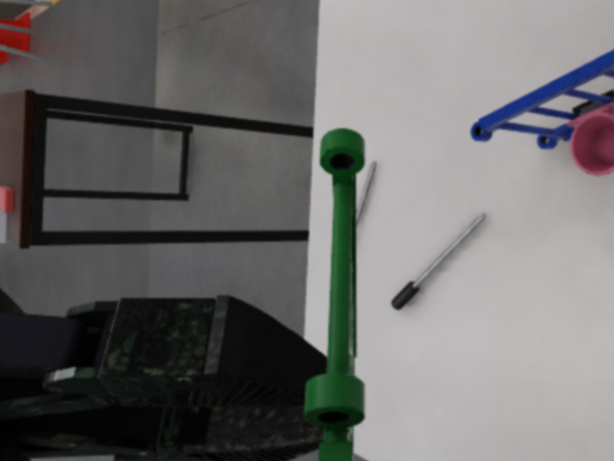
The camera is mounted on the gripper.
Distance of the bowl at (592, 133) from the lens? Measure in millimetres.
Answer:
The depth is 439 millimetres.
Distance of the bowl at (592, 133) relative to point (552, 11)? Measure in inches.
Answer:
Just about 5.0 inches.
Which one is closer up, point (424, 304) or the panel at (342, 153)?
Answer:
I'd say the panel at (342, 153).
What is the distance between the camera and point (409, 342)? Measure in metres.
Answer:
Roughly 0.646 metres.
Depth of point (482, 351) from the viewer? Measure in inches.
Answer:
The camera is 22.4 inches from point (482, 351).
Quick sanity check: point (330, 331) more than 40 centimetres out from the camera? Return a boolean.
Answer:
false
